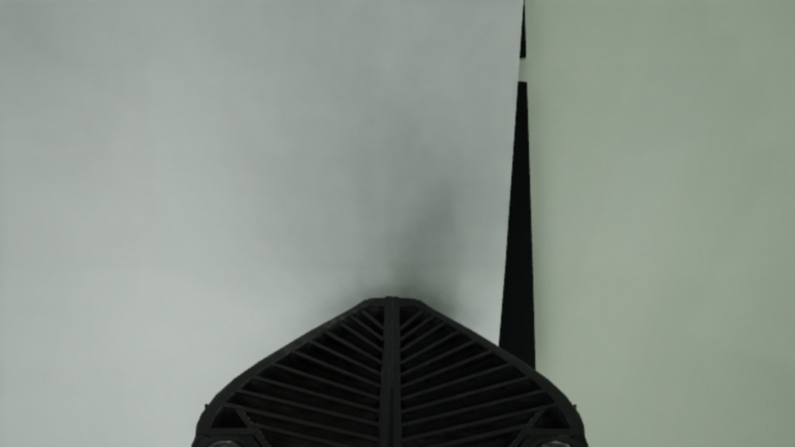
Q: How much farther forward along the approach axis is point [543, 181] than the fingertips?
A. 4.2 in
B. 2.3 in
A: A
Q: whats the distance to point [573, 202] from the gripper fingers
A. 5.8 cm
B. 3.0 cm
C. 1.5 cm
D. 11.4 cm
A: D
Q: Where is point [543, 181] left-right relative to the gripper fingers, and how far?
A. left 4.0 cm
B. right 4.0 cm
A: B
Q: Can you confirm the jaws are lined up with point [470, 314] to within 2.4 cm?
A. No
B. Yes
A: B
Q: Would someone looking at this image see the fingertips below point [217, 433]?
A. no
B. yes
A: A
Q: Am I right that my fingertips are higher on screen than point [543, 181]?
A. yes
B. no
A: B
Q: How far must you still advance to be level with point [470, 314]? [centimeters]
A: 0.7 cm
